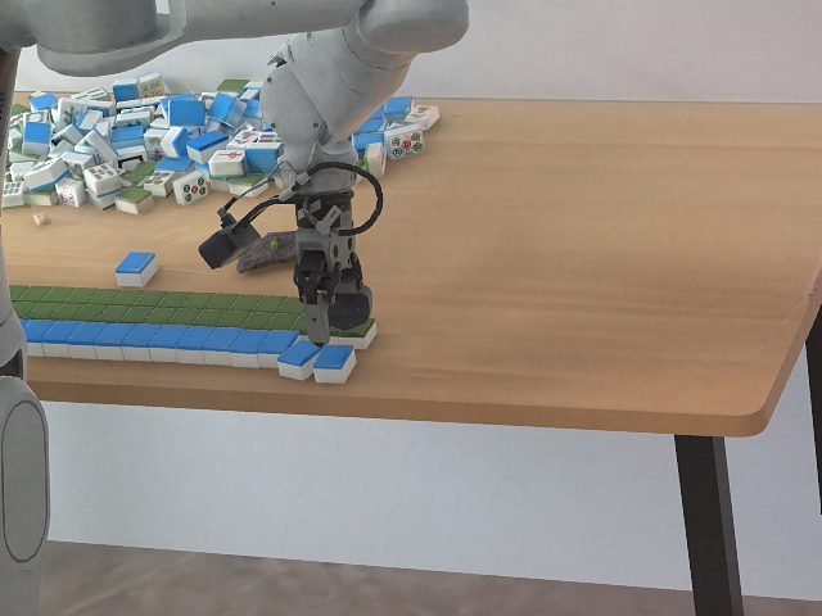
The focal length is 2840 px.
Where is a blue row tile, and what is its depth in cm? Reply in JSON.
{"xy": [335, 367], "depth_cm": 289.4}
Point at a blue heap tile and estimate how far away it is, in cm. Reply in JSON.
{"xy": [31, 139], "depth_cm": 340.9}
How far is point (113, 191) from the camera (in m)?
3.34
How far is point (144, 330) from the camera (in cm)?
302.1
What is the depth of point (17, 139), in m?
3.48
